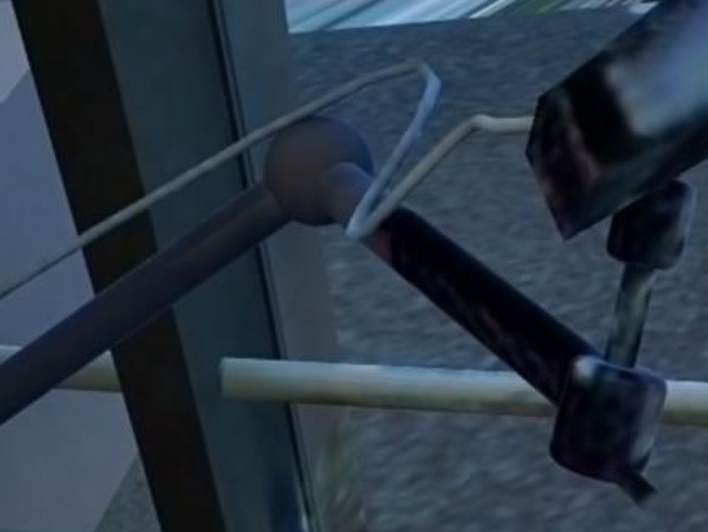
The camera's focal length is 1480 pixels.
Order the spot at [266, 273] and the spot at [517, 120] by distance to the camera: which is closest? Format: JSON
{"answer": "spot at [517, 120]"}
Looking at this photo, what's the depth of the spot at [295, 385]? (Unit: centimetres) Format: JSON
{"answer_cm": 118.9}
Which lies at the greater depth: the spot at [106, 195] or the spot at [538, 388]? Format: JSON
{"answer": "spot at [106, 195]"}
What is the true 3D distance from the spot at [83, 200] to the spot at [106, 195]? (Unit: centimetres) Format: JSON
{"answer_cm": 1.9}
